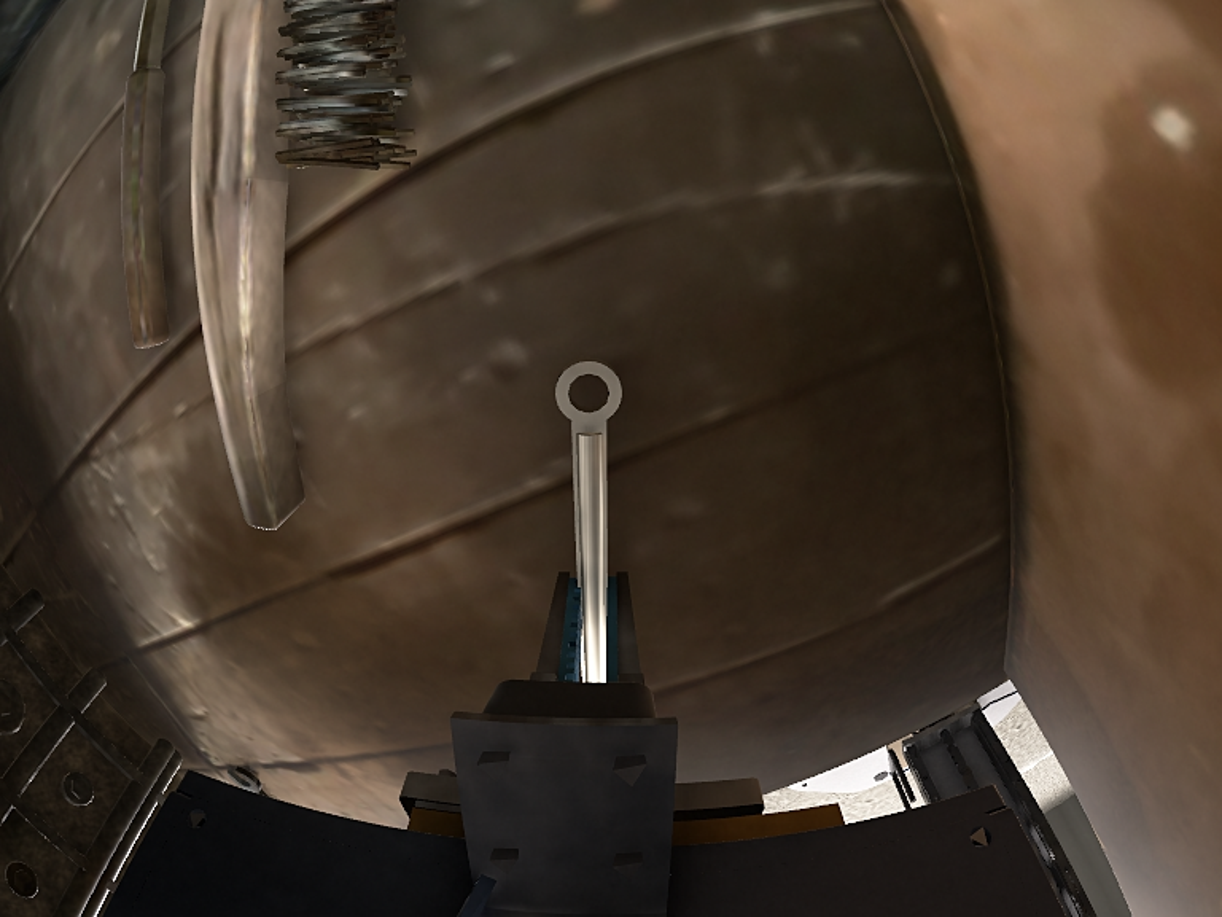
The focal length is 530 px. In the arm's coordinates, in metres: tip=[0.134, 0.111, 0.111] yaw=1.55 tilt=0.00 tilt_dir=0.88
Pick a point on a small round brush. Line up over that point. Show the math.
Small round brush: at (142, 239)
Going straight down, the gripper lands at: (594, 560)
Gap right in the picture: about -0.160 m
Gap up in the picture: about 0.129 m
Picture right, in the arm's axes = (cos(yaw), sin(yaw)) = (cos(1.55), sin(1.55)) = (0.021, 1.000)
Picture up, in the arm's axes = (-sin(yaw), cos(yaw)) = (-1.000, 0.021)
Move = gap right * picture right + gap up * picture up = -0.160 * (0.021, 1.000) + 0.129 * (-1.000, 0.021) = (-0.132, -0.157) m
Target = tip + move = (0.134, 0.111) + (-0.132, -0.157) = (0.002, -0.046) m
Length of the move = sqrt((-0.132)^2 + (-0.157)^2) = 0.205 m
Lined up before the move (within 0.02 m)? 0.205 >= 0.02, so no
